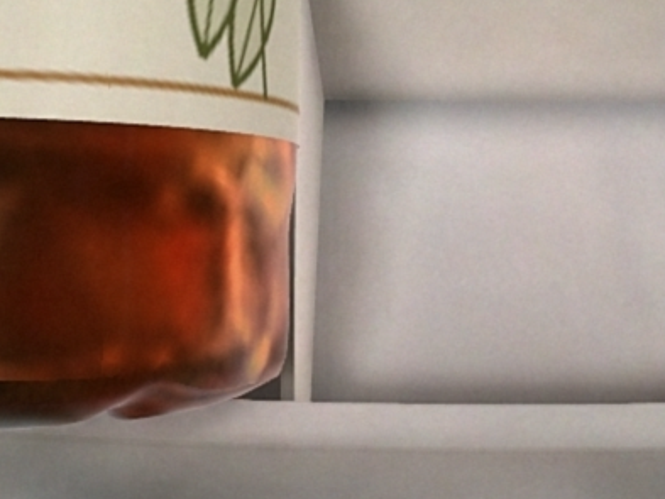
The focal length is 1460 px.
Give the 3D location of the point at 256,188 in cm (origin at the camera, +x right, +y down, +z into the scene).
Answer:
(-0.8, -0.6, 15.3)

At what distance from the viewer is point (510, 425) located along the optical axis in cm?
16.6

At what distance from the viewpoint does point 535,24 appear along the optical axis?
18.7 cm

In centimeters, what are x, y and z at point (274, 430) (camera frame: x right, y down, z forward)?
(-0.7, 2.1, 16.8)

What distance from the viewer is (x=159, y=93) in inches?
5.55

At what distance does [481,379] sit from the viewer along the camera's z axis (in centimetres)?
19.0

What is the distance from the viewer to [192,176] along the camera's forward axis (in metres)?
0.144

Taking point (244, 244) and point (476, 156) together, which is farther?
point (476, 156)

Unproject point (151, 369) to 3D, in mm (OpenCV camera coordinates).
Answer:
(-17, 12, 142)

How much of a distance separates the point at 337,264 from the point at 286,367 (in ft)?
0.097

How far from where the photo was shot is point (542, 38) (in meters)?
0.190

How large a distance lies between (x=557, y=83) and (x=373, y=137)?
0.027 m

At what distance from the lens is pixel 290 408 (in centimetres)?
16.8

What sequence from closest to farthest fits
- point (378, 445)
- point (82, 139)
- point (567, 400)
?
point (82, 139) → point (378, 445) → point (567, 400)

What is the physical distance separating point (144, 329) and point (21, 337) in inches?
0.46

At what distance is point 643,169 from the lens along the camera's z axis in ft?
0.657

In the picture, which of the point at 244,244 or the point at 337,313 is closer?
the point at 244,244

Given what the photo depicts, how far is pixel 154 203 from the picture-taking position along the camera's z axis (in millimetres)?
142

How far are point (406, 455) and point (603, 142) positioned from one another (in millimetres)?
59

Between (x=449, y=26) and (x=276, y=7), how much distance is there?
0.039m

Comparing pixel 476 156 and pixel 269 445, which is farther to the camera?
pixel 476 156

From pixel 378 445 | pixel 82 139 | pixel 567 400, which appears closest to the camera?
pixel 82 139
